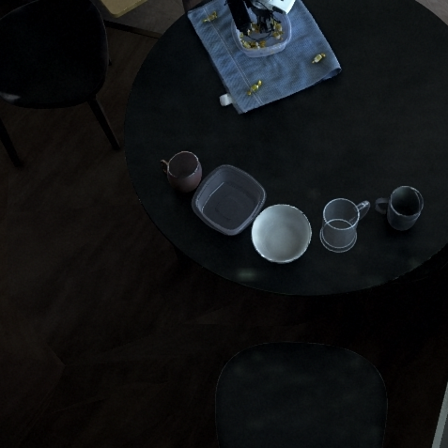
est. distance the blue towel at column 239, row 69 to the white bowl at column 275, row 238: 0.6 m
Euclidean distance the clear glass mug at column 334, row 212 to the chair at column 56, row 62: 1.3 m
